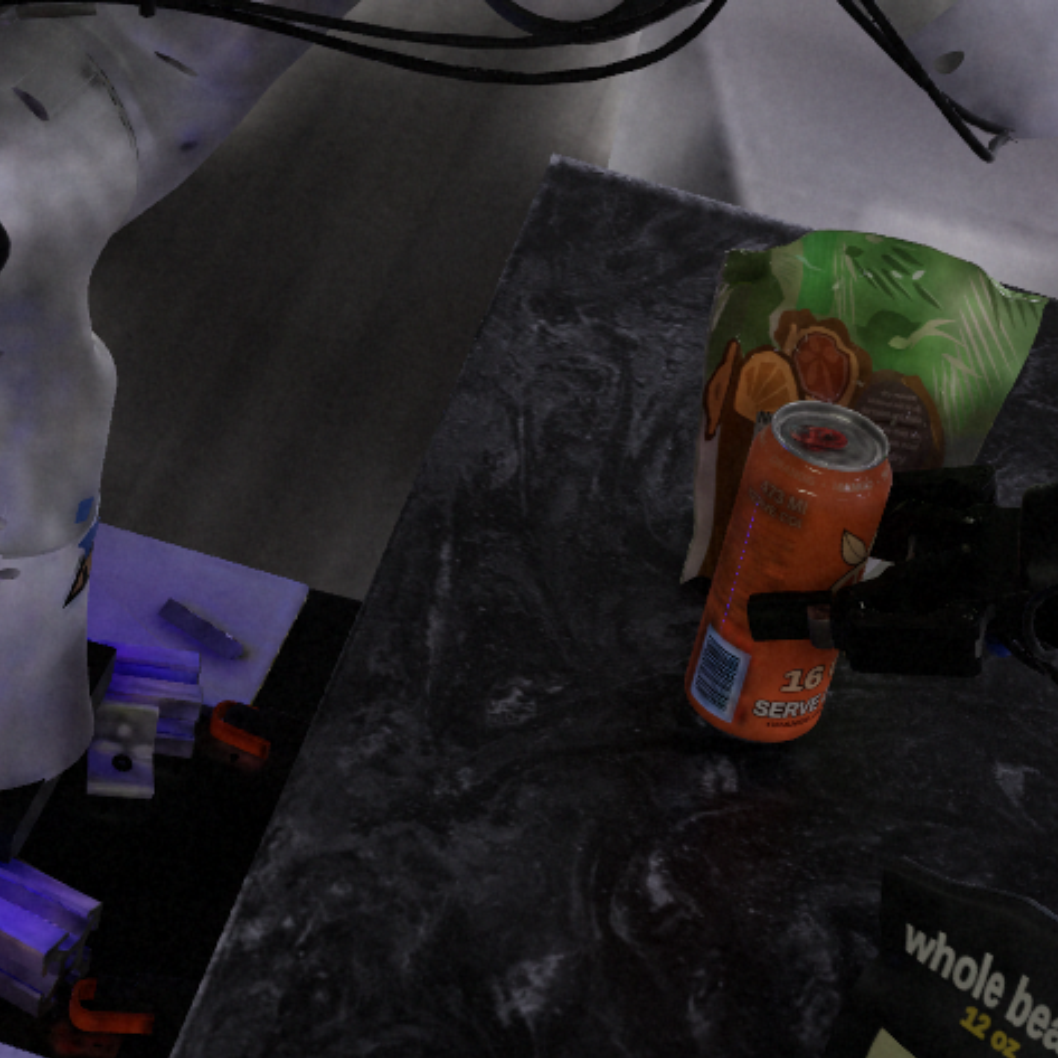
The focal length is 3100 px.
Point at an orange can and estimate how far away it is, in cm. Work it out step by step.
Position in the image: (732, 683)
Opposite edges: (738, 739), (839, 405)
Size in pixels = √((839 - 738)² + (739 - 405)²) = 349 px
True size ≈ 16.3 cm
Depth = focal length × true size / size in pixels = 3100 × 16.3 / 349 = 144.8 cm
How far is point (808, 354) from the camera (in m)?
1.500
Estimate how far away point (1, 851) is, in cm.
152.8
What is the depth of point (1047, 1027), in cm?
117.6
